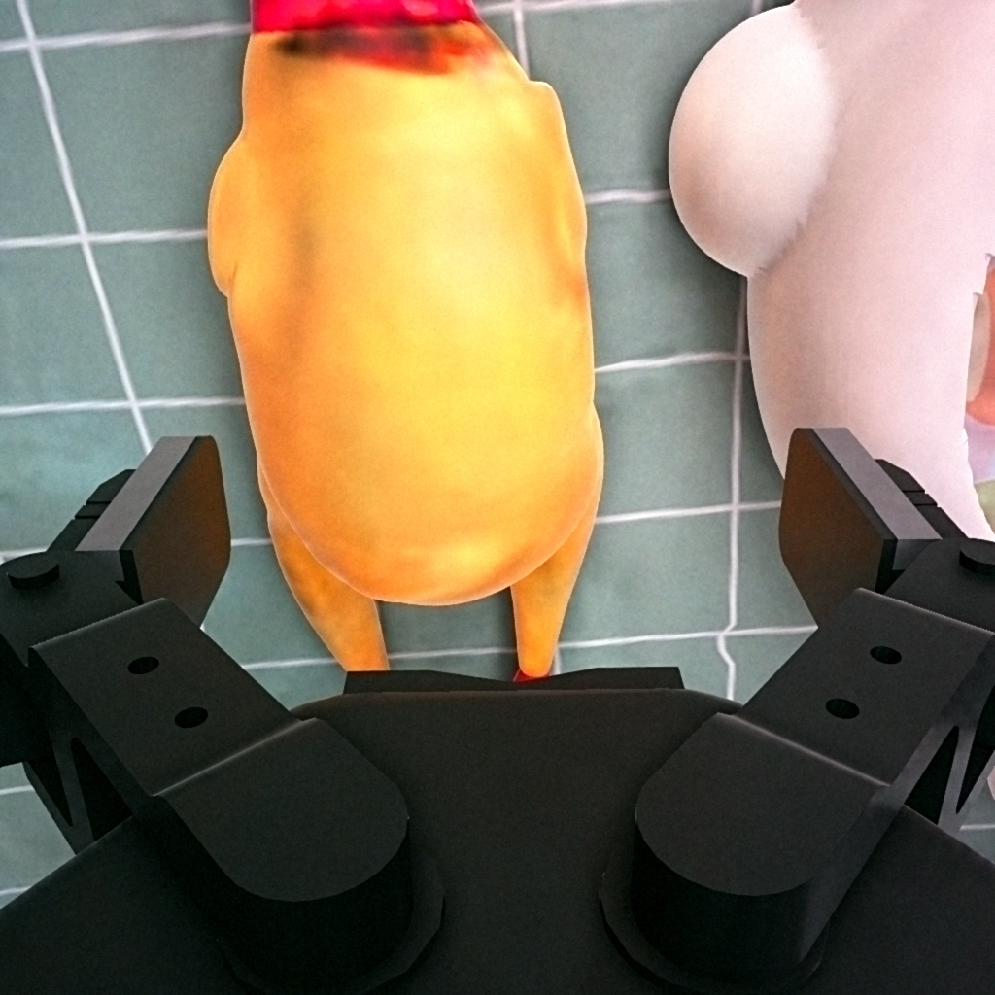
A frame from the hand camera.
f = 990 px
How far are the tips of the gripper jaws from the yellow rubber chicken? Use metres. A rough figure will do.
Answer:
0.02
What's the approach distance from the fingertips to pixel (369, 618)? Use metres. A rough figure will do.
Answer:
0.07
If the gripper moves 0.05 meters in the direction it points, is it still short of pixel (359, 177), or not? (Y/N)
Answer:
N
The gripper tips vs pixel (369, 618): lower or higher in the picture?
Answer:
higher
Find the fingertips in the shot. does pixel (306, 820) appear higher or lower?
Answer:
lower
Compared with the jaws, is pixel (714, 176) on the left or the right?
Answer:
right
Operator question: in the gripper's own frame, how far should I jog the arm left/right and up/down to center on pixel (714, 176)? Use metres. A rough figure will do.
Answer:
0.04 to the right, 0.04 up
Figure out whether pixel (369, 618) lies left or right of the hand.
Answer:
left
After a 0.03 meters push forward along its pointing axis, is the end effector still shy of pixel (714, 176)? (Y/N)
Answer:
Y
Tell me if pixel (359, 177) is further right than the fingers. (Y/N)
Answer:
N
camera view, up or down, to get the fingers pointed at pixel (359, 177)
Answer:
up
